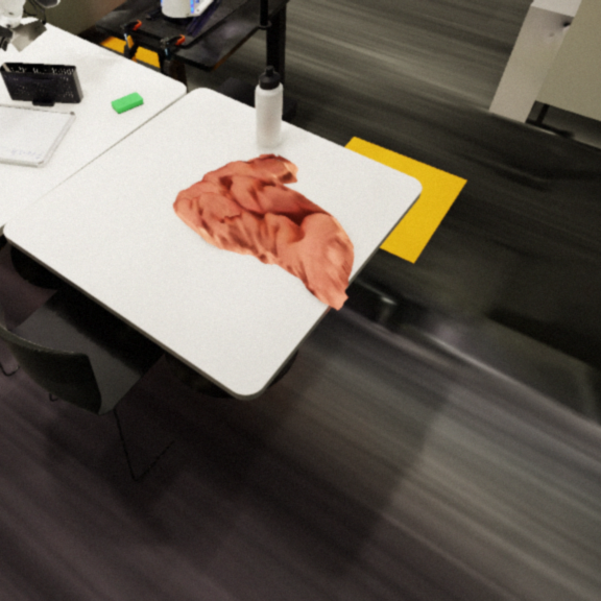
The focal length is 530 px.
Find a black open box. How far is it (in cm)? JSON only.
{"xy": [41, 95], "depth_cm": 187.5}
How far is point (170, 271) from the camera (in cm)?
143.7
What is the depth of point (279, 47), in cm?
283.0
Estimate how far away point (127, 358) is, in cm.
159.1
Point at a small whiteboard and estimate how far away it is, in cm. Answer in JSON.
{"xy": [16, 145], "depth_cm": 174.3}
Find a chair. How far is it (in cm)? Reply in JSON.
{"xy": [65, 361], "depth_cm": 127.6}
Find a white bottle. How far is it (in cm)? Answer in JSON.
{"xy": [269, 133], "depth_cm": 169.4}
